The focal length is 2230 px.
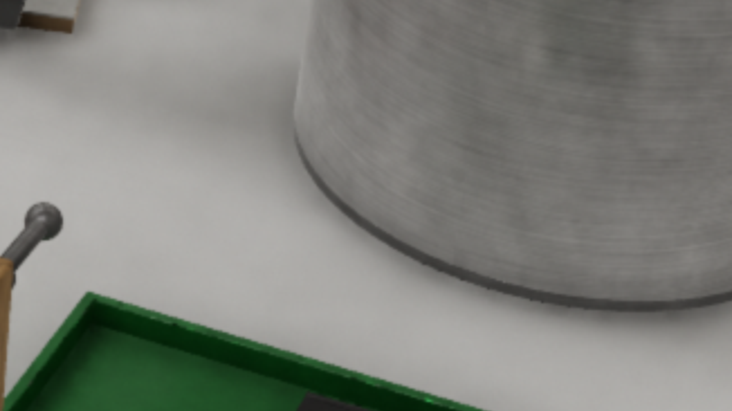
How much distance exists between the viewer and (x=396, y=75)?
578 millimetres

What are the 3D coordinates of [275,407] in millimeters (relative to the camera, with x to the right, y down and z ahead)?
(-21, 47, 522)

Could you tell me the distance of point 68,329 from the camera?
1.721 ft

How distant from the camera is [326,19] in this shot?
1.978 ft

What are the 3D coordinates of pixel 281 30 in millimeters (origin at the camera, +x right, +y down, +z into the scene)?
(-26, -55, 699)

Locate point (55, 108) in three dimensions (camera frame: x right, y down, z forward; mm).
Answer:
(-89, -28, 639)

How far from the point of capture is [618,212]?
57.2 centimetres

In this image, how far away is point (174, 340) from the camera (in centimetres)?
53.5

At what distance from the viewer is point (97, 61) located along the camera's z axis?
665mm

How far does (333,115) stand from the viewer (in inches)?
23.84

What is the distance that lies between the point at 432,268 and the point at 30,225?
18.8 centimetres

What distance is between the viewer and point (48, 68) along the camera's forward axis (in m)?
0.66

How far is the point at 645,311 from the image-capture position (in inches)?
23.26
